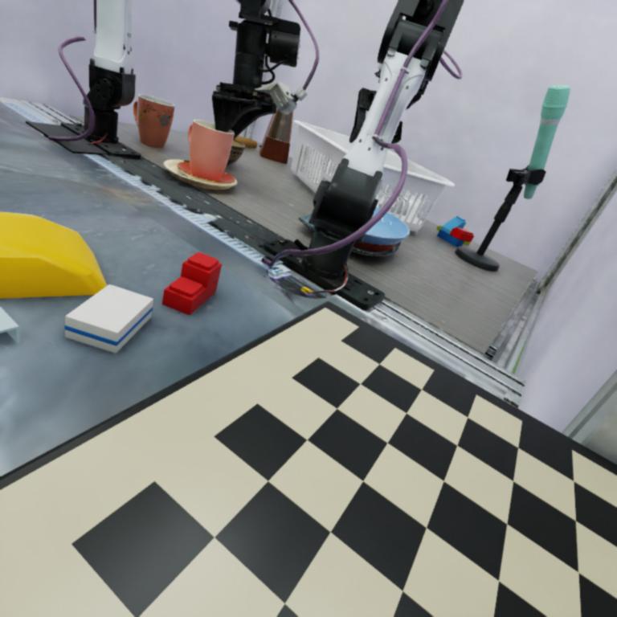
From the lens, the red step-shaped block at [189, 296] is about 16 inches away.
As far as I can tell, the spot at pixel [151, 55] is 45 inches from the camera.
Taking the white box at [108, 319] as the reference, the spot at pixel [183, 310] is farther away by 3 inches.
In camera coordinates, the black microphone stand at [480, 259] has a depth of 37 inches.
